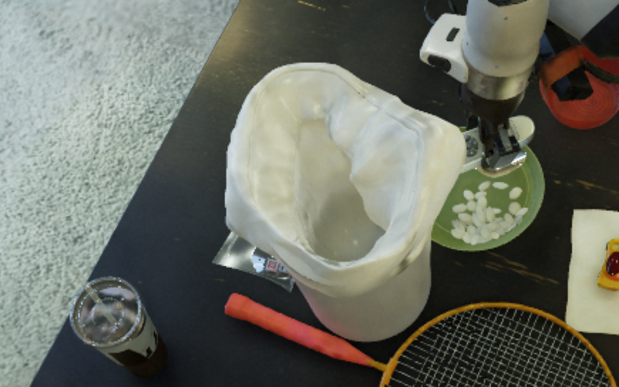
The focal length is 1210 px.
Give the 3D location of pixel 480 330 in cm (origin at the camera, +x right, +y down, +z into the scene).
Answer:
(21.5, 17.3, 151.8)

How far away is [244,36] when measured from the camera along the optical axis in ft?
5.864

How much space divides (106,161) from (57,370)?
2.224 feet

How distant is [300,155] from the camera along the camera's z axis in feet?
4.521

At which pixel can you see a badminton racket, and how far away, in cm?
[300,330], 153.3 cm

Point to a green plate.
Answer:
(532, 184)

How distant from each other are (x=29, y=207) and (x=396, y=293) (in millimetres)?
1047

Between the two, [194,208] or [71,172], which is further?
[71,172]

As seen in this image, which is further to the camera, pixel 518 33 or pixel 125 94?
pixel 125 94

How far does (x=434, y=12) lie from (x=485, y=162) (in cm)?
31.6

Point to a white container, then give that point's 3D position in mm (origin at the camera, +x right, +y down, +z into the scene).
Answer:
[337,137], at (31, -61, 1313)

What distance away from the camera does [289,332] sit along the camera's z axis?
1535 millimetres

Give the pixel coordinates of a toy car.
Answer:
[615,262]

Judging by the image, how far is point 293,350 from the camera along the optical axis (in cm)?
155.0

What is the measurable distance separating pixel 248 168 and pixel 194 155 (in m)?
0.409

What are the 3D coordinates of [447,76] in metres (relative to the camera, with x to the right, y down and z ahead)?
(0.194, -0.165, 1.695)

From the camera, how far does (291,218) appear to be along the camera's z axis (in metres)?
1.304

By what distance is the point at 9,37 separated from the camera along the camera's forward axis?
93.45 inches

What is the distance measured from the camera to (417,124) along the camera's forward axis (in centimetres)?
125.0

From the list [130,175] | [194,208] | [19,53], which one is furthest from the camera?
[19,53]

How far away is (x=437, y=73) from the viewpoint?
1.700 metres
